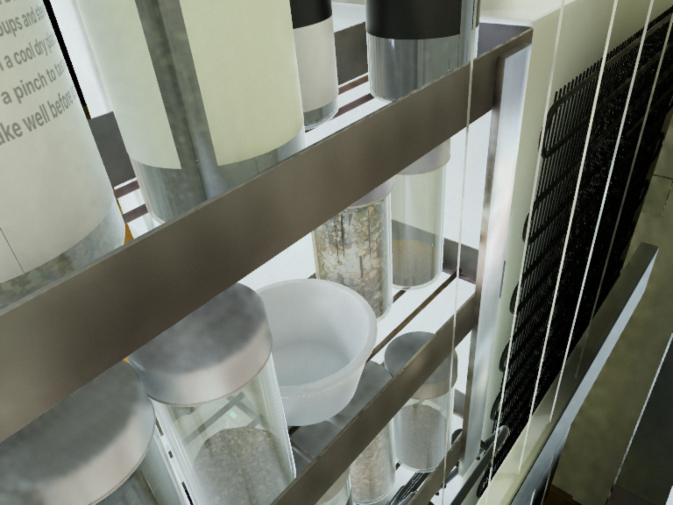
> How far away does pixel (646, 439) sit from the point where this was shot? A rough figure will do.
About 1.89m
> How far back from the lens is pixel (264, 261)? A rough figure will do.
About 0.14m
> Distance of pixel (402, 32) from camera < 0.1m? Reply YES or NO.
NO
> How far does the camera sit from pixel (517, 193)? A rough figure will do.
About 0.45m
> Which is closest to the camera between pixel (343, 151) and pixel (138, 331)?
Pixel (138, 331)
> How far is pixel (517, 193) from pixel (343, 151)? A rough figure will do.
About 0.33m
> Straight-line distance, pixel (643, 343) to pixel (264, 261)? A rough figure will do.
About 1.40m
> is pixel (643, 343) closer than 2m to the camera
Reply YES or NO.
YES
